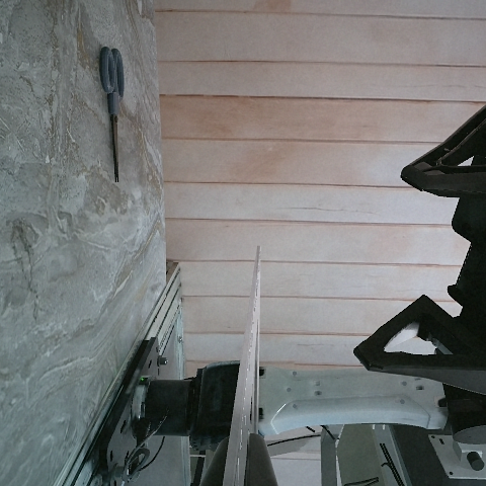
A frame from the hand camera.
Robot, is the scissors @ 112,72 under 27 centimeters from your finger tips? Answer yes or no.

no

